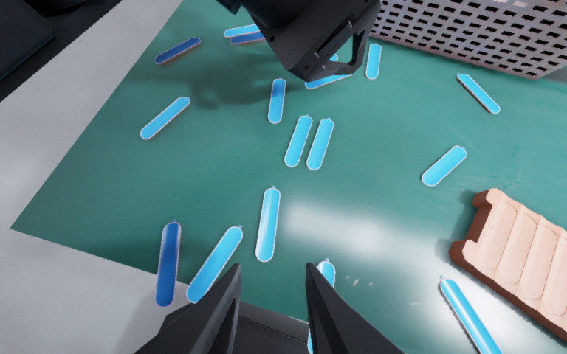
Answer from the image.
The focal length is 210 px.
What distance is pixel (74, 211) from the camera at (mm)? 174
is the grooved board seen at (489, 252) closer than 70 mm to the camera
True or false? false
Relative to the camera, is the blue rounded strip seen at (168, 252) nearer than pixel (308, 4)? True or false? false
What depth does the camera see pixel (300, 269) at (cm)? 16.1
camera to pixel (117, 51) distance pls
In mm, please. 1246
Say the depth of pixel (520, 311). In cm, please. 15.4
